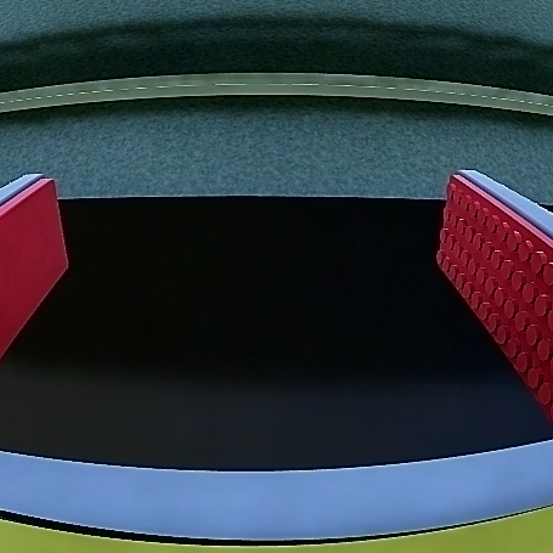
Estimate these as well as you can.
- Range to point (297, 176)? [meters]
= 0.91
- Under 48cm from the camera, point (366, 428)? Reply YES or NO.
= NO
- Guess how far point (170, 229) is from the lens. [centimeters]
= 86
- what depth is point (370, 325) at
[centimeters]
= 80
